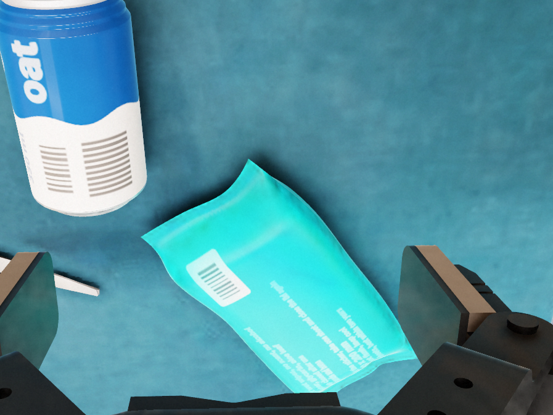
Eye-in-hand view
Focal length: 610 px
What's the depth of point (x=9, y=186) in this frame (inches)? Number only. Answer: 14.8
I'm wondering how far the blue white drink can at pixel (x=64, y=66) is from point (x=9, y=186). [inches] Number only. Answer: 5.3
Can you tell if the blue white drink can at pixel (x=64, y=66) is closer to the camera than the teal wet wipes pack at pixel (x=268, y=279)? Answer: Yes.
If you measured straight from the teal wet wipes pack at pixel (x=268, y=279) to point (x=360, y=370) with a ruler, what would you get (inches)? Number only. Answer: 5.4
